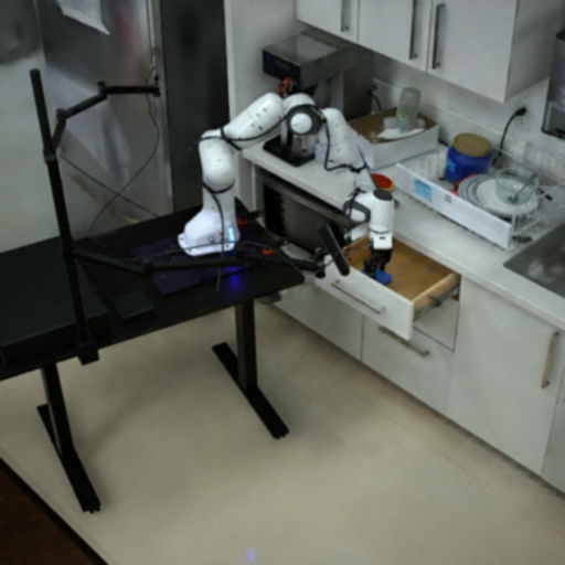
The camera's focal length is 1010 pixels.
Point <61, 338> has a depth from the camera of 3.24 m.
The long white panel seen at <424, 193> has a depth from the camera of 3.75 m.
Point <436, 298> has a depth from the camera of 3.58 m.
